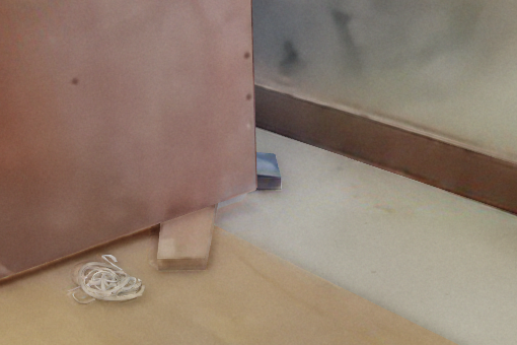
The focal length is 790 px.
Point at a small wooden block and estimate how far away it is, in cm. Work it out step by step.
Location: (174, 246)
Endpoints: (159, 233), (211, 238)
Span in the image = sqrt((211 - 159)^2 + (238 - 233)^2) = 52 px
True span: about 6.2 cm
Depth = focal length * true span / span in the image = 790 * 6.2 / 52 = 94.2 cm
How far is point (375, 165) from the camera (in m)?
1.041
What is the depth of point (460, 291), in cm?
84.0
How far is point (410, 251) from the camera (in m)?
0.901
